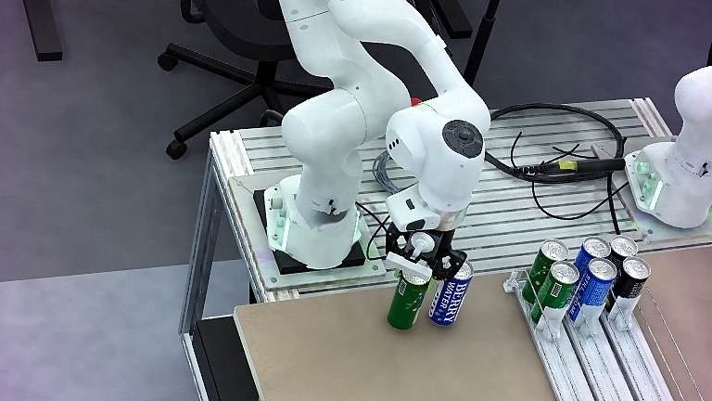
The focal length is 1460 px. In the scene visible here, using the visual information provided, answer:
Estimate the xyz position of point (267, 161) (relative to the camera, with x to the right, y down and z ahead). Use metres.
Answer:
(-0.182, -0.079, 3.004)

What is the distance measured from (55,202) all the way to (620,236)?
5.651 feet

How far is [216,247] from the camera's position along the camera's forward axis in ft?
12.60

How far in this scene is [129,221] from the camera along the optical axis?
3842 mm

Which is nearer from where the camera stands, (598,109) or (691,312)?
(691,312)

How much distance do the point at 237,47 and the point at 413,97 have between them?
847mm

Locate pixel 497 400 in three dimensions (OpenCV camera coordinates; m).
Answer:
(0.244, 0.345, 2.520)

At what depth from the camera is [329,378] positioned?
2.48 m

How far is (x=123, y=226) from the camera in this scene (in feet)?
12.56

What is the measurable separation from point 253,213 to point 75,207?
1099 millimetres

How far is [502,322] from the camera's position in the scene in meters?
2.65

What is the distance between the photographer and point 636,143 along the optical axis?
3262mm

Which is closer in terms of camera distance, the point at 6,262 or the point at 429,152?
the point at 429,152

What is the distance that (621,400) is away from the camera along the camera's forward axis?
256.1 centimetres

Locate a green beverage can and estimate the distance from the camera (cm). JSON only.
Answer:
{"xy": [401, 319], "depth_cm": 255.5}

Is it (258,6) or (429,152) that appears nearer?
(429,152)

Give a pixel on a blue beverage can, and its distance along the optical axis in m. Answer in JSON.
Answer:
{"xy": [604, 271], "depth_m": 2.585}

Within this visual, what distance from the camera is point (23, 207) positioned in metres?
3.80

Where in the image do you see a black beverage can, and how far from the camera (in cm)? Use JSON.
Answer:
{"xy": [628, 286], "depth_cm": 263.1}

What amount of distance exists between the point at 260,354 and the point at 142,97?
1.84 meters
